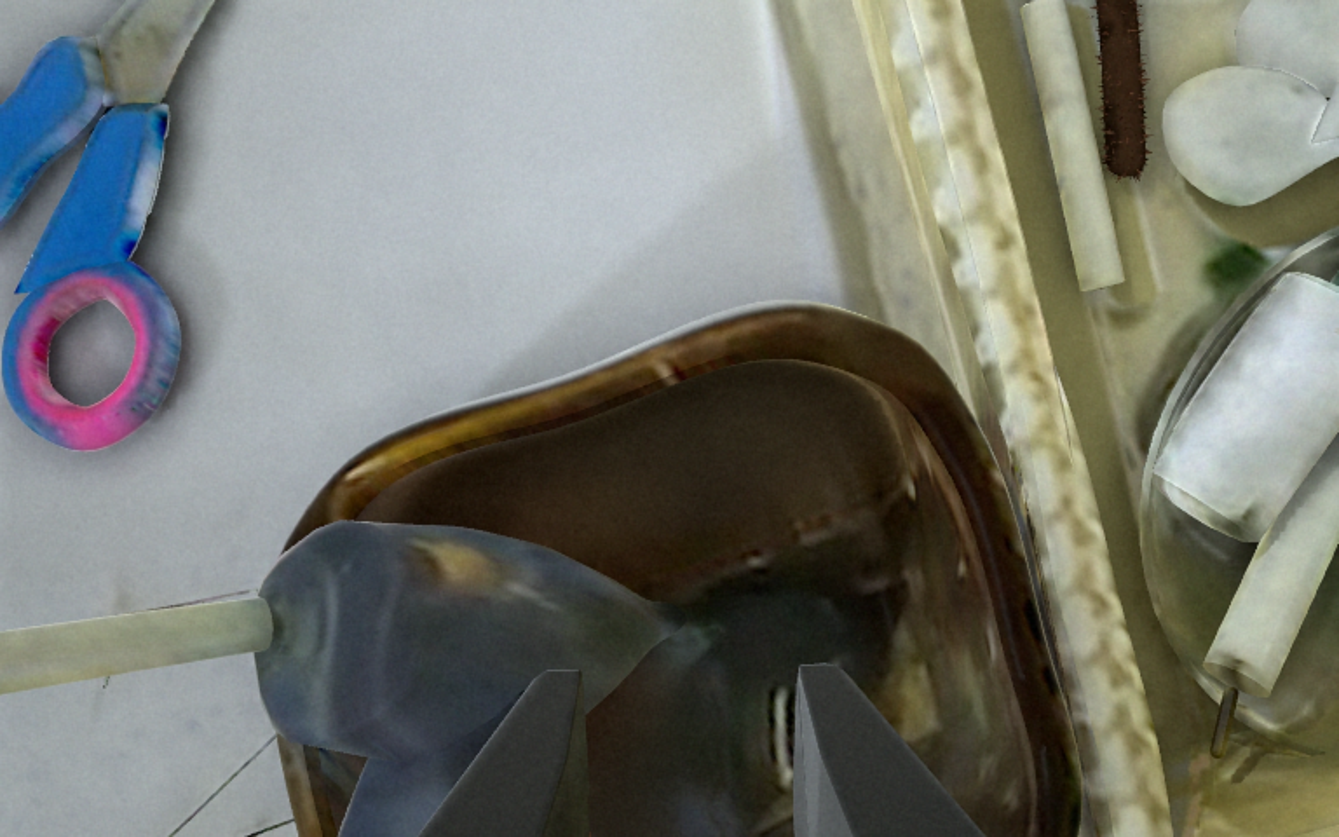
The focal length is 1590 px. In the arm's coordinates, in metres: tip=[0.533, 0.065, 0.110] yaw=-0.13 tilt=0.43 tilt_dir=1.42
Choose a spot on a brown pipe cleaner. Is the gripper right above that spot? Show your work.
Brown pipe cleaner: pixel (1120, 56)
Where the gripper would land: (665, 431)
Gap right in the picture ≈ 0.090 m
Gap up in the picture ≈ 0.071 m
Picture right, in the arm's axes = (cos(yaw), sin(yaw)) = (cos(-0.13), sin(-0.13)) = (0.992, -0.130)
Picture up, in the arm's axes = (-sin(yaw), cos(yaw)) = (0.130, 0.992)
Move = gap right × picture right + gap up × picture up = 0.090 × (0.992, -0.130) + 0.071 × (0.130, 0.992) = (0.099, 0.059) m
Target = tip + move = (0.533, 0.065) + (0.099, 0.059) = (0.632, 0.124) m
Distance to move = √(0.099² + 0.059²) = 0.115 m
Lined up (within 0.02 m)? 0.115 ≥ 0.02, so no
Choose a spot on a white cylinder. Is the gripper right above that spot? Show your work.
White cylinder: pixel (1247, 482)
Where the gripper would land: (665, 431)
Gap right in the picture ≈ 0.107 m
Gap up in the picture ≈ -0.008 m
Picture right, in the arm's axes = (cos(yaw), sin(yaw)) = (cos(-0.13), sin(-0.13)) = (0.992, -0.130)
Picture up, in the arm's axes = (-sin(yaw), cos(yaw)) = (0.130, 0.992)
Move = gap right × picture right + gap up × picture up = 0.107 × (0.992, -0.130) + (-0.008) × (0.130, 0.992) = (0.105, -0.022) m
Target = tip + move = (0.533, 0.065) + (0.105, -0.022) = (0.638, 0.043) m
Distance to move = √(0.105² + (-0.022)²) = 0.107 m
Lined up (within 0.02 m)? 0.107 ≥ 0.02, so no
